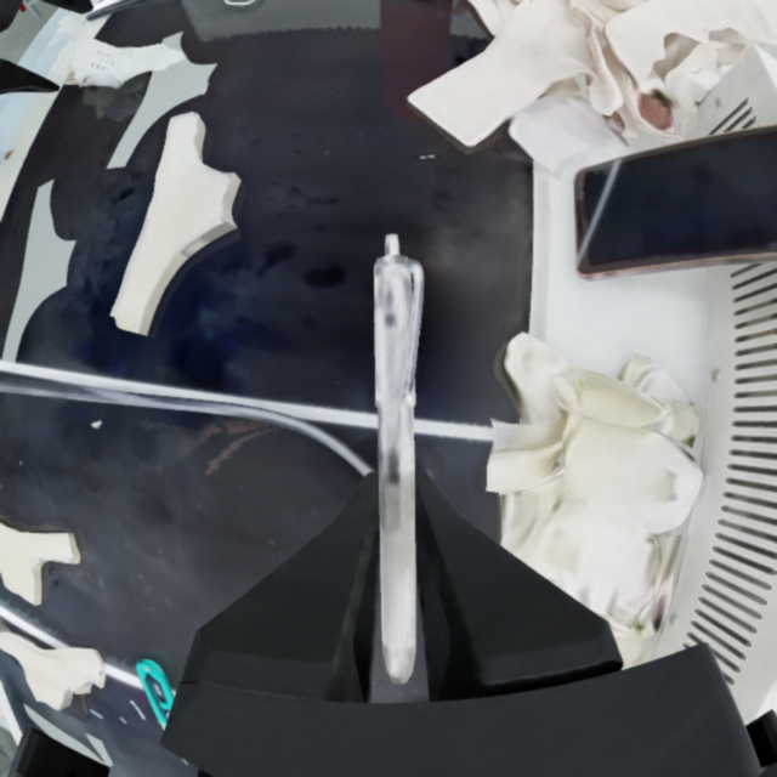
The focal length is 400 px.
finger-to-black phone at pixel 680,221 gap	19.0 cm.
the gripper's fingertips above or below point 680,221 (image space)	Below.
